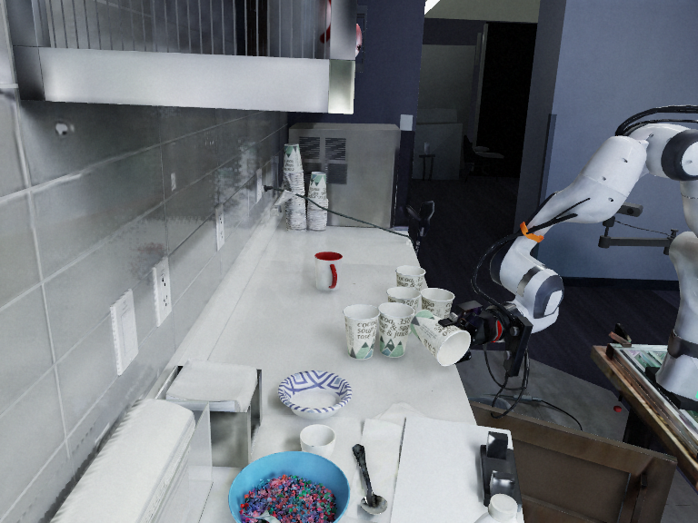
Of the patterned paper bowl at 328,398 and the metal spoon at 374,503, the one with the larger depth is the patterned paper bowl.
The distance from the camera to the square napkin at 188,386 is 91.0cm.
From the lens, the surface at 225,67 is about 51.8cm away.
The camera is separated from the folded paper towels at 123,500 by 58.0cm.
